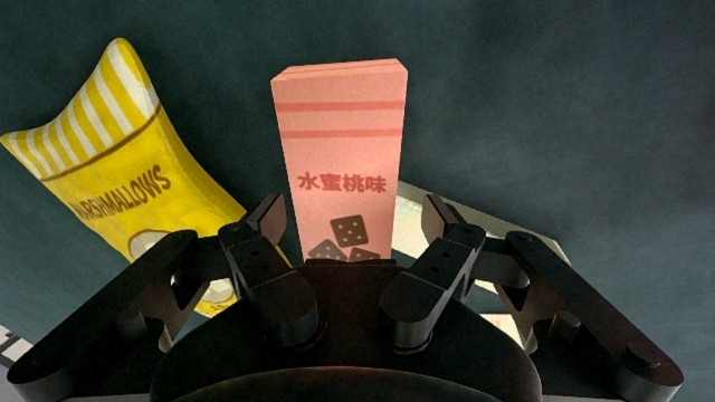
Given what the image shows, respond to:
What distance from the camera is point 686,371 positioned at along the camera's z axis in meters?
0.233

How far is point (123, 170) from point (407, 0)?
210 mm

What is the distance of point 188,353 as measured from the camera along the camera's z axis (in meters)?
0.057

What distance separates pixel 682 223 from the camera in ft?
0.539

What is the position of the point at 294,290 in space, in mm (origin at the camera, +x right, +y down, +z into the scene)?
(-15, 21, 62)

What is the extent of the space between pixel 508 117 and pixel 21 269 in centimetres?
62.2

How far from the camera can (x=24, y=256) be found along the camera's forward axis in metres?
0.347

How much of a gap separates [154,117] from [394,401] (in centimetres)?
20.7

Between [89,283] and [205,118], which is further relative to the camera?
[89,283]

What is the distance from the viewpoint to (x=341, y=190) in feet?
0.417

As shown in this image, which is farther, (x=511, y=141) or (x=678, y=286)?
(x=678, y=286)

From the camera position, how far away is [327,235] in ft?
0.473

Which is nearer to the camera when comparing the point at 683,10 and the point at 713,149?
the point at 683,10

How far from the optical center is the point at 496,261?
100 mm

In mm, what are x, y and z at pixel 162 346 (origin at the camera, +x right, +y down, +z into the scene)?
(-51, 38, 68)

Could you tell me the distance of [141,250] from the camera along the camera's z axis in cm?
21.8

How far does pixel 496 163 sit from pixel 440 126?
0.044m
